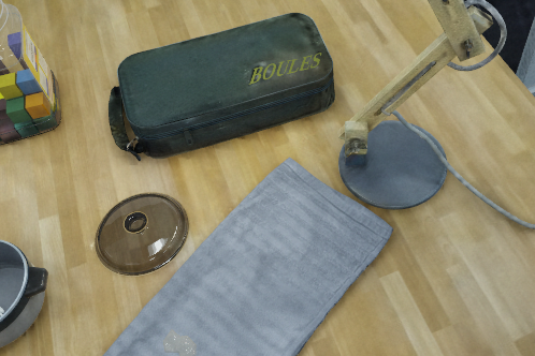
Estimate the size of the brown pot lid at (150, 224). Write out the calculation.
True size ≈ 12.5 cm
Edges: (106, 269), (176, 199)
Size in pixels = √((176 − 106)² + (269 − 199)²) = 99 px
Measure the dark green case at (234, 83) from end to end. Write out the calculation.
True size ≈ 34.4 cm
Edges: (108, 116), (331, 58)
Size in pixels = √((331 − 108)² + (116 − 58)²) = 230 px
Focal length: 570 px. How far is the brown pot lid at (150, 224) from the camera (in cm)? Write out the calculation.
Depth = focal length × true size / size in pixels = 570 × 12.5 / 99 = 72.0 cm
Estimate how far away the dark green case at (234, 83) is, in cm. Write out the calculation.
Depth = focal length × true size / size in pixels = 570 × 34.4 / 230 = 85.3 cm
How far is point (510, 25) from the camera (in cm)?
203.0
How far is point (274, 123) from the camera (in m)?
0.840
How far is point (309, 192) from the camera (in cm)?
77.0
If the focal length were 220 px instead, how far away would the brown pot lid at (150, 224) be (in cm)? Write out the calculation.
Depth = focal length × true size / size in pixels = 220 × 12.5 / 99 = 27.8 cm
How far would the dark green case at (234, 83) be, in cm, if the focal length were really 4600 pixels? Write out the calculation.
Depth = focal length × true size / size in pixels = 4600 × 34.4 / 230 = 688.0 cm
